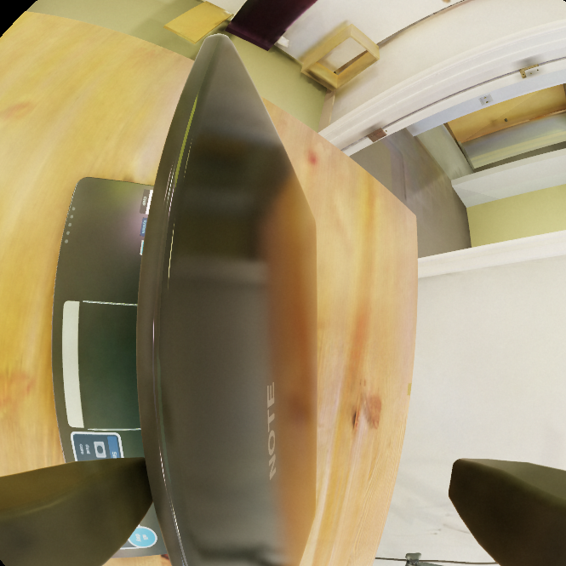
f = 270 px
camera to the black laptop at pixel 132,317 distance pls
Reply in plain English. Roughly 16.3 centimetres.
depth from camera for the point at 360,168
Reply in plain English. Approximately 37.5 centimetres.
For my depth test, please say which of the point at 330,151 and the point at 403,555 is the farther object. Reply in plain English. The point at 403,555 lies farther out.
